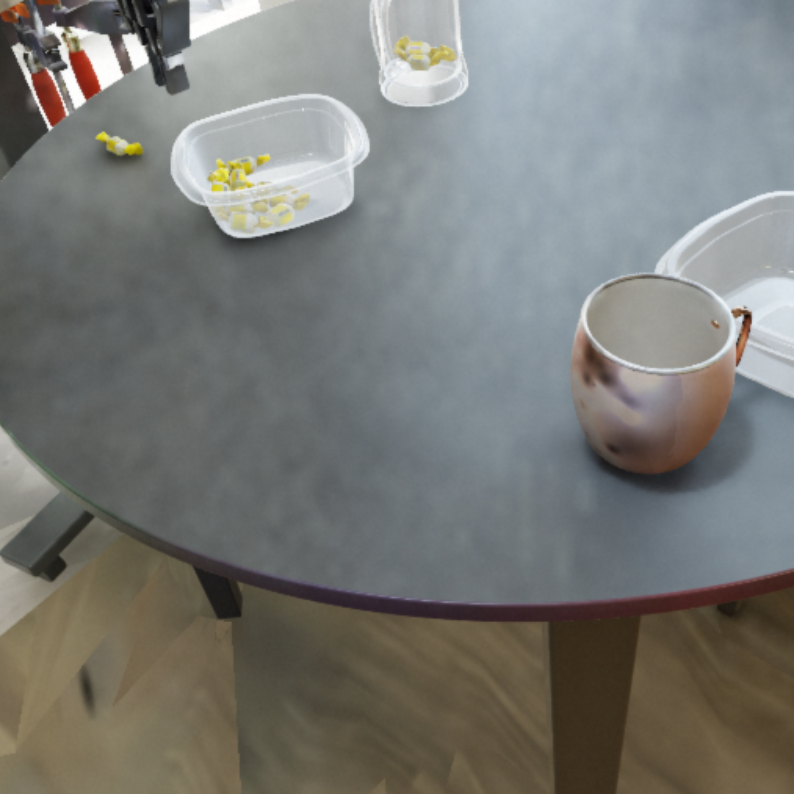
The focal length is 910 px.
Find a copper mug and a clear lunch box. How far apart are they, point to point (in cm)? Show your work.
Copper mug: pixel (649, 404), depth: about 51.5 cm
Clear lunch box: pixel (307, 133), depth: about 90.5 cm
Gap across the image: about 37.1 cm
Depth gap = 90.5 - 51.5 = 39.0 cm
Distance = sqrt(gap across the image^2 + depth gap^2) = sqrt(37.1^2 + 39.0^2) = 53.8 cm
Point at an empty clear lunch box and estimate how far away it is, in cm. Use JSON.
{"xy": [765, 257], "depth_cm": 70.5}
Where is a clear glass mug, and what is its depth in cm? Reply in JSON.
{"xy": [431, 28], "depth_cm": 91.9}
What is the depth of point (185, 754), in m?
1.285
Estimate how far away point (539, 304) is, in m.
0.714
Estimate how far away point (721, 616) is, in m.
1.344
